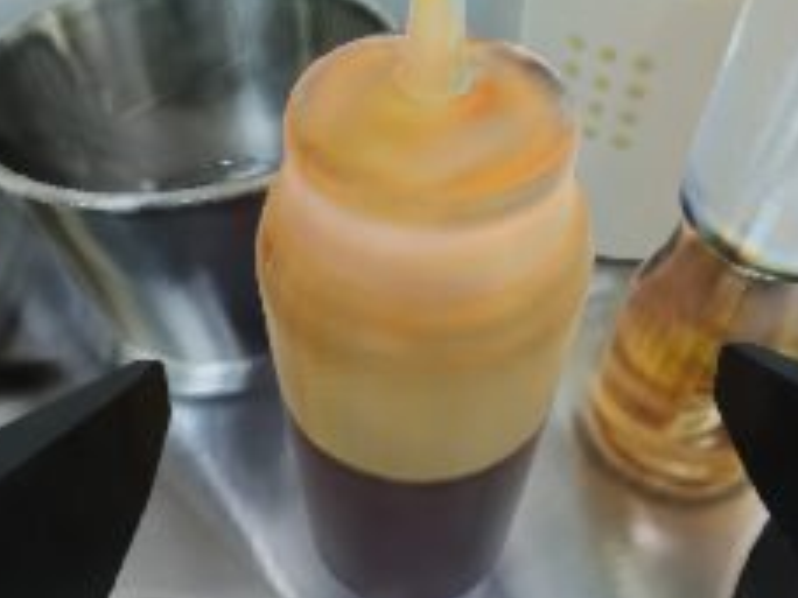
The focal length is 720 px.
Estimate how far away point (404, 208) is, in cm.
10.8
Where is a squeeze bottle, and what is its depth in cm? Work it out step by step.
Position in the image: (372, 428)
Opposite edges: (280, 381), (556, 395)
Size in pixels = √((556 - 280)² + (395 - 381)²) = 276 px
Actual size ≈ 5.8 cm
Distance = focal length × actual size / size in pixels = 720 × 5.8 / 276 = 15.1 cm
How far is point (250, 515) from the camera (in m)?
0.244
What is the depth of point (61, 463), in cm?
8.1
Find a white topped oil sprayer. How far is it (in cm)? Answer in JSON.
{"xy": [778, 215], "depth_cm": 16.1}
